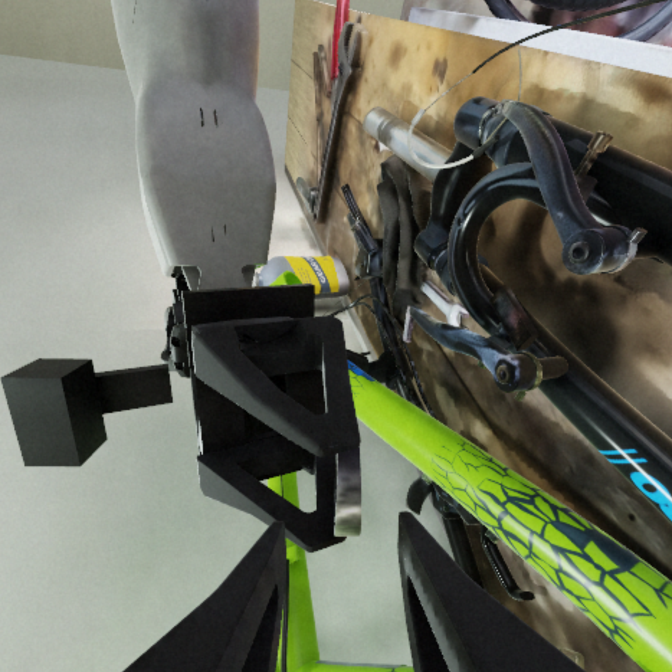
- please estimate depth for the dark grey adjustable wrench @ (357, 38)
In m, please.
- I'd say 0.63 m.
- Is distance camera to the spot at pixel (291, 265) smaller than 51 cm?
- no
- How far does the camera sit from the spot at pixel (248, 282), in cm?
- 28 cm or so.
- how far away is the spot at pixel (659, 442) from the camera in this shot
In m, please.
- The depth is 0.21 m.
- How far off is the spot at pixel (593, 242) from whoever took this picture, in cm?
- About 18 cm.
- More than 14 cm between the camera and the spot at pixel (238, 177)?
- yes
